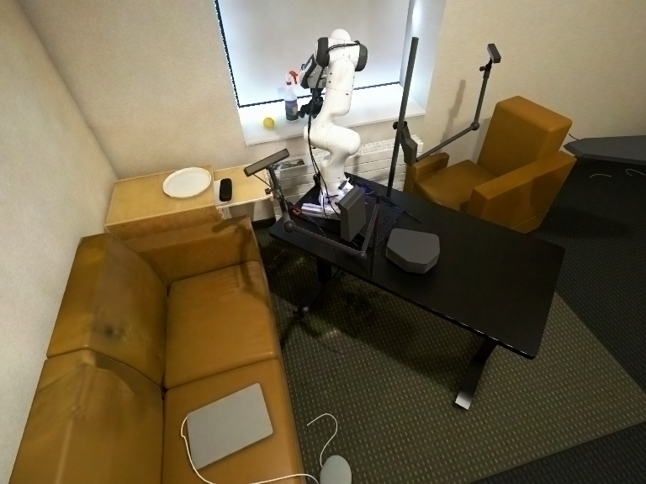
Given the laptop at (207, 431) and the spray bottle at (291, 110), return the one farther from the camera.
The spray bottle.
Depth to the white plate at (176, 186), please.
195 cm.
What's the depth of the grey angular block at (417, 255) in this frame?
143 cm.
What distance separates the surface at (439, 112) from the camera?
238 cm.
How far from the camera would you say the surface at (112, 321) is?
133 cm.
How much greater is the camera distance to the surface at (498, 13) than to the surface at (60, 59)?
37 cm.
Please compute the straight-line distance between the surface at (294, 3) and the surface at (112, 321).
195 cm.
If I drew a straight line from the white plate at (176, 186) to the spray bottle at (291, 110), how long would it be?
87 cm.
